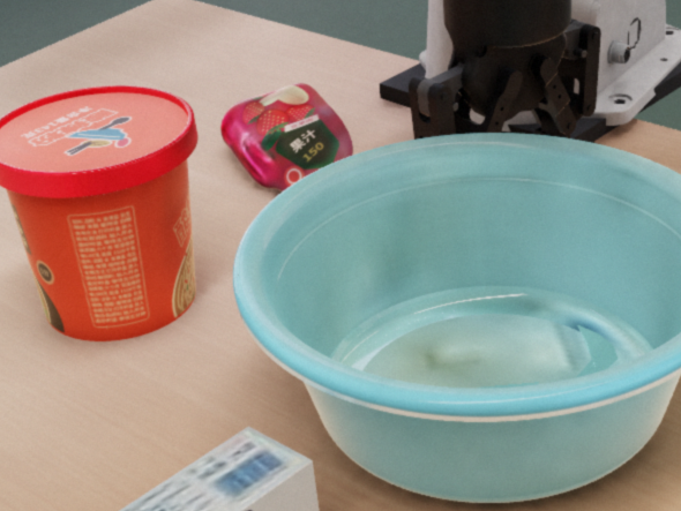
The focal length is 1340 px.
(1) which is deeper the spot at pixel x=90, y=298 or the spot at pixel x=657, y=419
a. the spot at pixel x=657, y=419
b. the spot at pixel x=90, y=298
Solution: b
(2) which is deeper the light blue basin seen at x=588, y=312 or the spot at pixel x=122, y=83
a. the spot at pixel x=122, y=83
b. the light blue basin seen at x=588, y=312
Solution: a
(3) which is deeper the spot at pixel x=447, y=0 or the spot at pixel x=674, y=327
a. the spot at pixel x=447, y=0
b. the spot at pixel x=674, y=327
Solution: a
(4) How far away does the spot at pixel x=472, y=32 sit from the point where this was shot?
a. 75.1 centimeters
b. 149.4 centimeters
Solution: a
